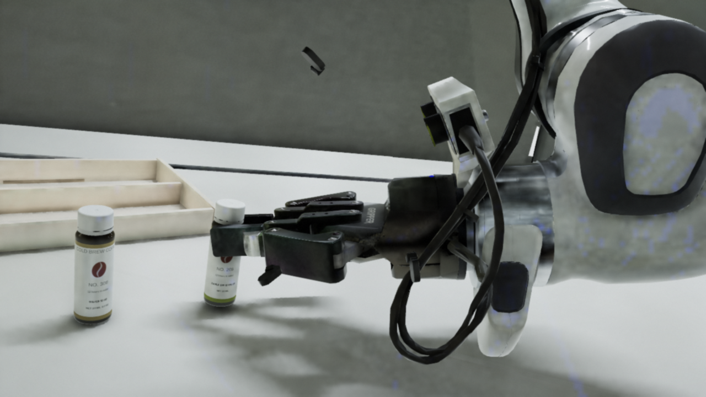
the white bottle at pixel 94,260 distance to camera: 0.36 m
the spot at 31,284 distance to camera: 0.41 m
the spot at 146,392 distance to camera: 0.32 m
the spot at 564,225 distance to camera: 0.35 m
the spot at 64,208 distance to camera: 0.55 m
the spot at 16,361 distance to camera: 0.33 m
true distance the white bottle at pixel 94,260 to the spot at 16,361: 0.07 m
